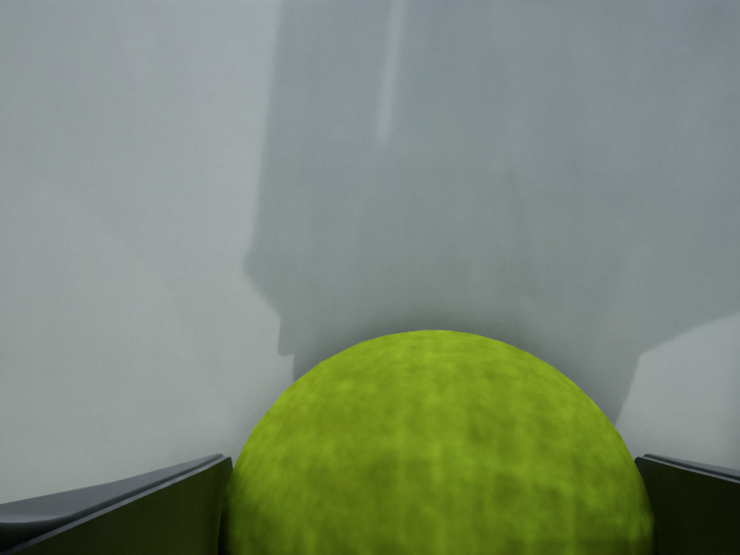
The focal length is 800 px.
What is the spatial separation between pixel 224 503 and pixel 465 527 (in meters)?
0.040

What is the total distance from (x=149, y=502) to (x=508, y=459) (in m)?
0.042

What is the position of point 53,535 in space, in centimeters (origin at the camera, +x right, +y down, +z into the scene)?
(-2.4, 2.0, 6.1)

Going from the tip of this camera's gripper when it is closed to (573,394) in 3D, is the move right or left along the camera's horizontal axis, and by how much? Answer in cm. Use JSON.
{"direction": "right", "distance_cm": 2.0}

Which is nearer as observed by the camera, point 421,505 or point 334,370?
point 421,505

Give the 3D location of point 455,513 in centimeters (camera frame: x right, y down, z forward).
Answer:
(1.0, 2.7, 9.3)

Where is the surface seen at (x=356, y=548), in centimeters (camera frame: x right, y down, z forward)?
(-0.2, 3.2, 9.4)

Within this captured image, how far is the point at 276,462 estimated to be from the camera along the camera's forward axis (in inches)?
4.16

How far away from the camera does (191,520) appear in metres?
0.100

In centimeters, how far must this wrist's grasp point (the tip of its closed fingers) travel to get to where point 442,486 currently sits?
3.5

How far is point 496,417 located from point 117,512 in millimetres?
48

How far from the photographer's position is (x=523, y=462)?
0.320ft

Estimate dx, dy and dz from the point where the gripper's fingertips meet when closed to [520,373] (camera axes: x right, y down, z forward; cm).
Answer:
(1.2, -1.9, -1.9)

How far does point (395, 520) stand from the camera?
3.68 inches

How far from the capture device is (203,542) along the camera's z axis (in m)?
0.107

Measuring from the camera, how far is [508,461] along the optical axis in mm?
97

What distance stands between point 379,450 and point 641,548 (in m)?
0.037

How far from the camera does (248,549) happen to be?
4.07 inches

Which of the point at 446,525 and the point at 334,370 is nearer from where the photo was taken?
the point at 446,525

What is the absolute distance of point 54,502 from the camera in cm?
7.4

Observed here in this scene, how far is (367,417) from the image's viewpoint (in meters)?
0.102

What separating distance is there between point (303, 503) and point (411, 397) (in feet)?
0.062
